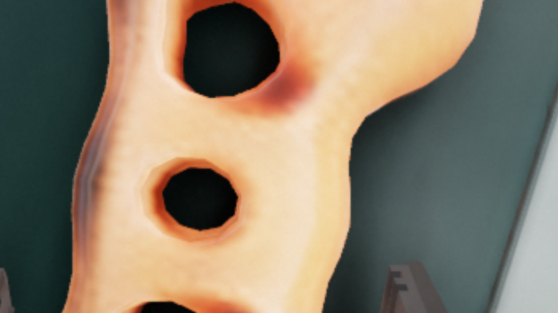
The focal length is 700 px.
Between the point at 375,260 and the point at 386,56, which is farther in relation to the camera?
the point at 375,260

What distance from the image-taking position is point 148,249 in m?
0.158

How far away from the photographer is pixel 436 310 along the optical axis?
140 millimetres

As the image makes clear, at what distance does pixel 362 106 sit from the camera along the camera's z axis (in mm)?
161

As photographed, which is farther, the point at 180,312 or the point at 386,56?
the point at 180,312

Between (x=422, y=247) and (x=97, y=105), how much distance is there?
0.095 metres

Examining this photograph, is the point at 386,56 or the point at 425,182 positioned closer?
the point at 386,56

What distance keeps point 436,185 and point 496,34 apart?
4.2 centimetres

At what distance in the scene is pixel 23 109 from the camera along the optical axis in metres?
0.189

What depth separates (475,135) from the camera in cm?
18.6

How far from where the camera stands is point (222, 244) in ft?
0.520

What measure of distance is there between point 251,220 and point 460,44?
60 mm

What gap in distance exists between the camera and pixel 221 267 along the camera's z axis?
0.517ft

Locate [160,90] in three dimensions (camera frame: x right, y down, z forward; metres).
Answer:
(-0.027, -0.015, 0.158)

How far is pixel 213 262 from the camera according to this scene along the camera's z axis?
158 millimetres

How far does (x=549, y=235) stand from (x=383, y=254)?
40 mm

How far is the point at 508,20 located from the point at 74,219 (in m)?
0.121

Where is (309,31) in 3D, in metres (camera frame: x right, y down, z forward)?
(0.006, -0.027, 0.155)

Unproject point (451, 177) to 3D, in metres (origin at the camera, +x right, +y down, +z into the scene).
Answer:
(0.044, 0.005, 0.186)

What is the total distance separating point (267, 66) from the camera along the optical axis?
18.8 centimetres
